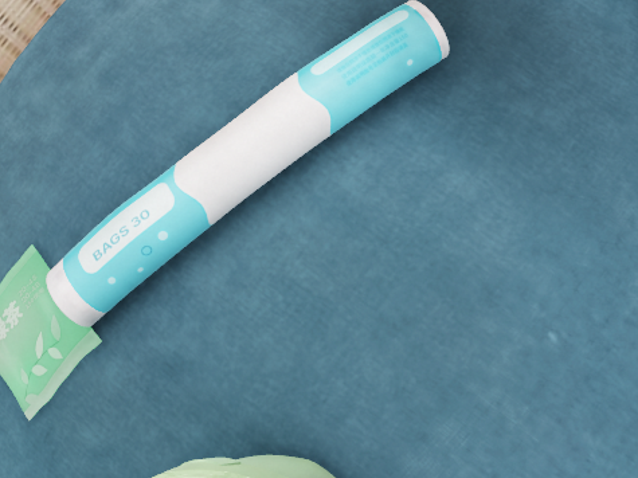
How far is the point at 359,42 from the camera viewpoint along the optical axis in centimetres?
34.6

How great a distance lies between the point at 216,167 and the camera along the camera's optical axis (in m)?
0.34

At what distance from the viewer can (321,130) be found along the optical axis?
0.35m

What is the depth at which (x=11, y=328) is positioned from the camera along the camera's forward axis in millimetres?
393

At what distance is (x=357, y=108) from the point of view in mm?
356

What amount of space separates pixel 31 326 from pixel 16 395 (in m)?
0.05

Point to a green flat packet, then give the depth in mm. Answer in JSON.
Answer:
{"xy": [20, 304], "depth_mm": 396}

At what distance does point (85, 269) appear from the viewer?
0.35 metres

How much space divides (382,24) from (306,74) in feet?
0.18

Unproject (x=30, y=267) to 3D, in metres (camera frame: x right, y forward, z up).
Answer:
(-0.218, 0.403, -0.018)

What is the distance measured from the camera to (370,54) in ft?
1.12

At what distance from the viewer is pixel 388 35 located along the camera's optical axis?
0.34m

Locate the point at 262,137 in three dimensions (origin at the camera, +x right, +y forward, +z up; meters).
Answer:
(-0.034, 0.344, 0.060)
